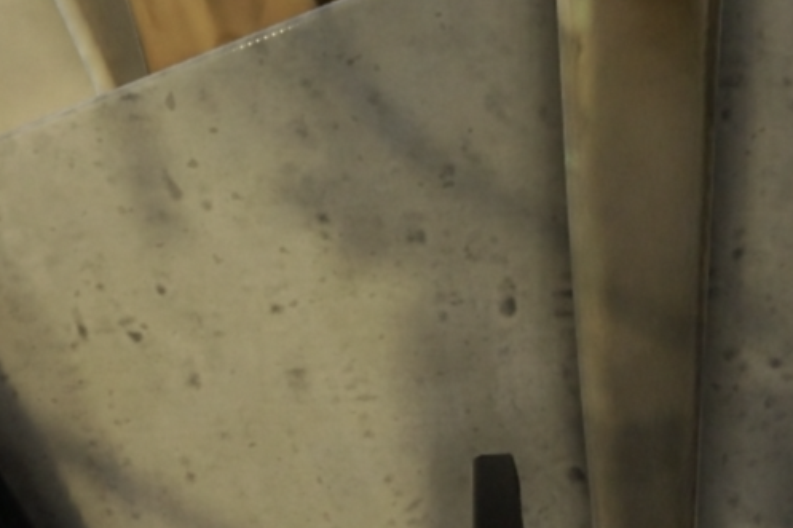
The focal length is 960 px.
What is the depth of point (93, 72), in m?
0.273
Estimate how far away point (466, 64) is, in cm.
16.9
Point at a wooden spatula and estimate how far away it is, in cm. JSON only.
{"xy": [654, 122], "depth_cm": 15.9}
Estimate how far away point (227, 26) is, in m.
0.271
